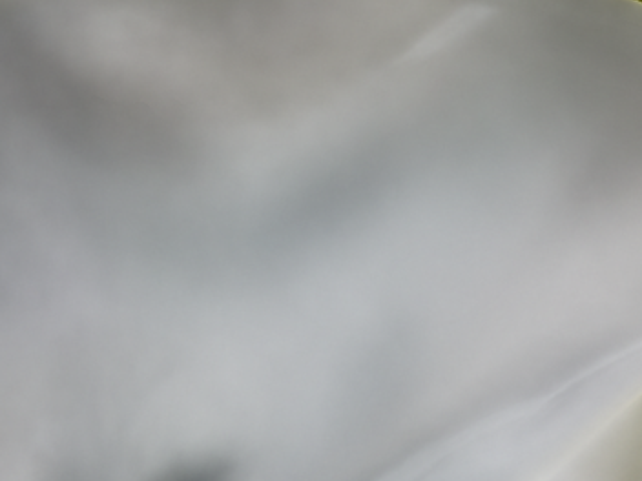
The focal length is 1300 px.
In this image, the depth of the spot at pixel (571, 13) is roughly 7.7 centimetres.
The spot at pixel (465, 163) is at a depth of 7.9 centimetres.
From the lens, the spot at pixel (207, 132) is about 7.8 centimetres away.
The depth of the spot at pixel (533, 398) is 8.5 centimetres.
Along the camera's viewing axis, the spot at pixel (331, 88) is 7.7 centimetres out.
